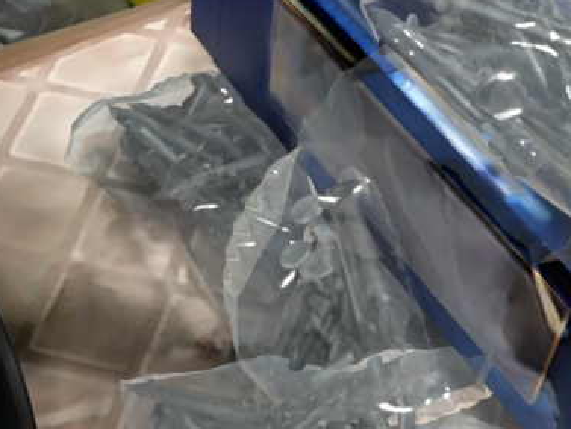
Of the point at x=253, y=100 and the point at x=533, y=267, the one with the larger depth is the point at x=253, y=100.
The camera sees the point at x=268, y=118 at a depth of 27.4 centimeters.
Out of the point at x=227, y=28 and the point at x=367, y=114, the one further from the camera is the point at x=227, y=28.
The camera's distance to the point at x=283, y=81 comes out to 25.9 centimeters.
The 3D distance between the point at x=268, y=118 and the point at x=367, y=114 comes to 4.3 centimeters.
